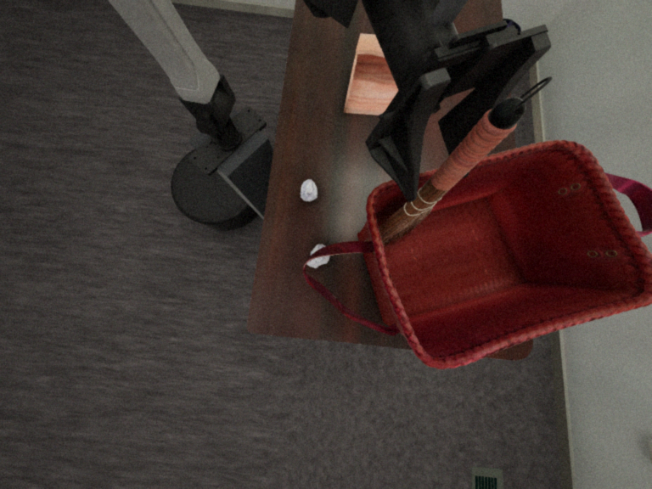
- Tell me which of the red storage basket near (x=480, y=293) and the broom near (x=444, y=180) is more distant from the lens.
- The red storage basket
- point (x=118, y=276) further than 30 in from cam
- Yes
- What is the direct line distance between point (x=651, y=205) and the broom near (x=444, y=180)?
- 15.3 in
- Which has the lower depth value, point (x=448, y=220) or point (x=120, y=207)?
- Point (x=448, y=220)
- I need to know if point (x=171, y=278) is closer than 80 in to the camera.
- Yes
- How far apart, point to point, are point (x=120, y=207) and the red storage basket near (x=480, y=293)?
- 69.6 in
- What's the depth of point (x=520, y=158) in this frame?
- 12.9 in
